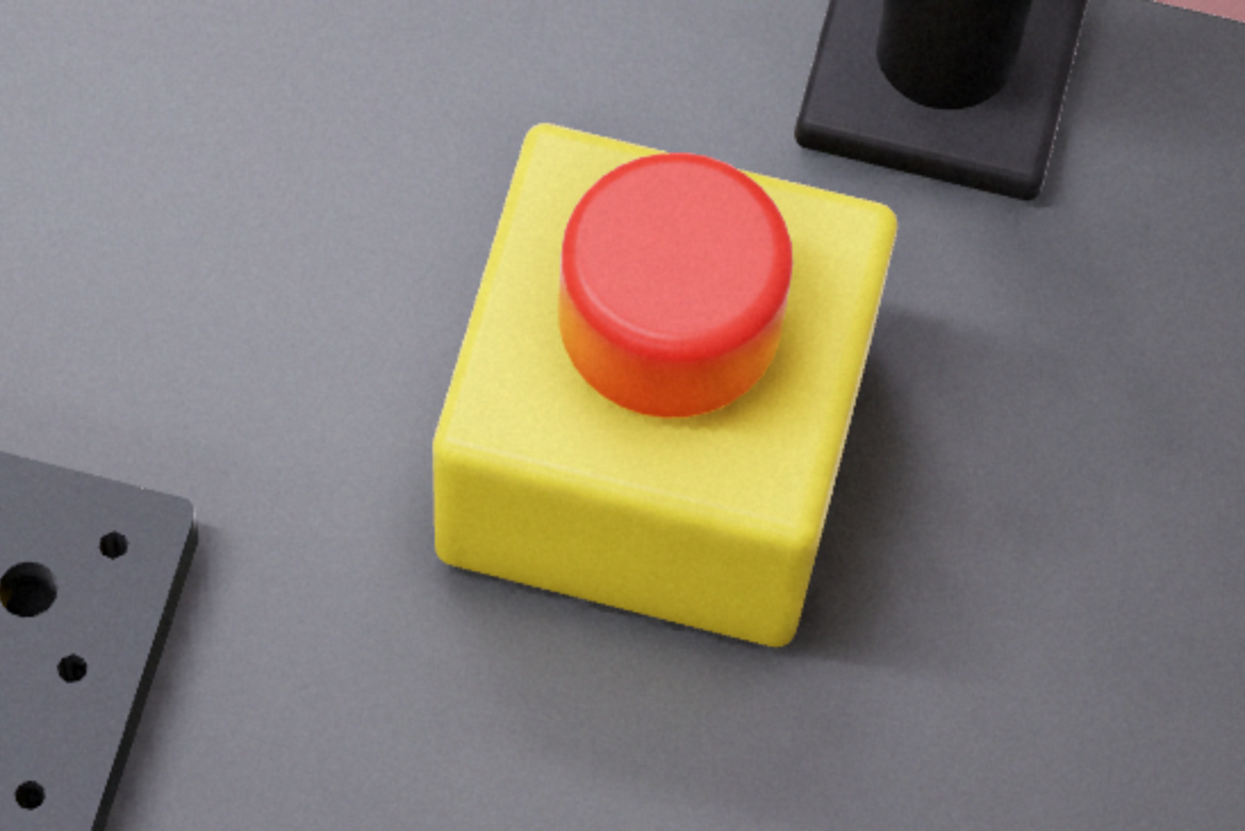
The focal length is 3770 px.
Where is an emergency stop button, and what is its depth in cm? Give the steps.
Location: (617, 356)
Opposite edges: (466, 331), (848, 430)
Size in pixels = √((848 - 466)² + (430 - 331)²) = 395 px
Real size ≈ 7.0 cm
Distance = focal length · real size / size in pixels = 3770 · 7.0 / 395 = 66.8 cm
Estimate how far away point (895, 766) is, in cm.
69.9
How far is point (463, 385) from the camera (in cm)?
66.8
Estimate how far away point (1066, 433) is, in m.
0.725
